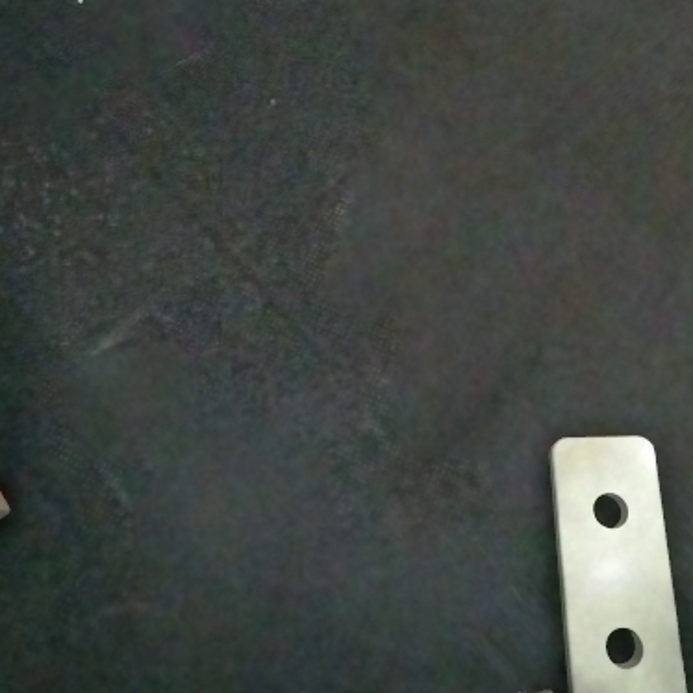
Question: Now determine: the whitish strip at 629,592 or the surface at 291,173, which is farther from the camera?
Answer: surface at 291,173

Question: Tell which is farther away: the surface at 404,147 or the surface at 690,475.
Answer: surface at 404,147

Question: Which object lies further away from the lens, the surface at 110,682 or the surface at 217,314?
Answer: surface at 217,314

Question: The surface at 632,58 farther than the surface at 280,617 by (cm)?
Answer: 5.0

